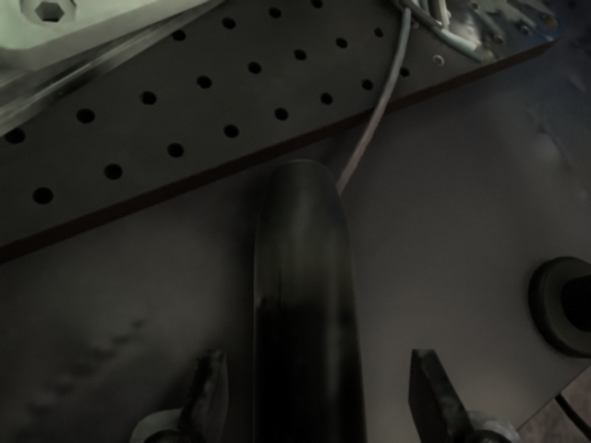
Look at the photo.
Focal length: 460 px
Give me the fingertip distance to the surface at (x=508, y=133).
Answer: 19.1 centimeters
what's the forward distance to the surface at (x=163, y=312) from the fingertips along the gripper's axis
Answer: 2.6 centimeters
how about the surface at (x=223, y=180), up or down from the gripper's centerline in the gripper cam?
Answer: up
How far to go forward till I'm level with the surface at (x=223, y=180)?
Answer: 6.7 centimeters
Would the tool's pointing direction hit within 4.5 centimeters of the surface at (x=163, y=312)?
Answer: no
